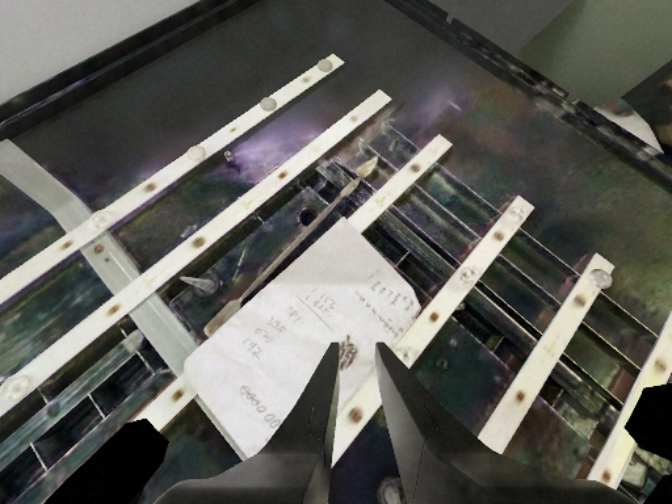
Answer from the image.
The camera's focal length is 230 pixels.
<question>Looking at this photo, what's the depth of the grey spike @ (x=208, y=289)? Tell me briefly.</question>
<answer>I'd estimate 169 mm.</answer>
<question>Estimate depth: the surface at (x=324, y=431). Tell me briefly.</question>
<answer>Estimated at 65 mm.</answer>
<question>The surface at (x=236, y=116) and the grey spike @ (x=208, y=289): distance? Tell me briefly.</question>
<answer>Straight line: 165 mm.</answer>
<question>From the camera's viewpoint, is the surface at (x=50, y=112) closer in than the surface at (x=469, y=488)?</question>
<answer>no</answer>
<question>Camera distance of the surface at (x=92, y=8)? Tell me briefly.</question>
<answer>Approximately 189 mm.</answer>
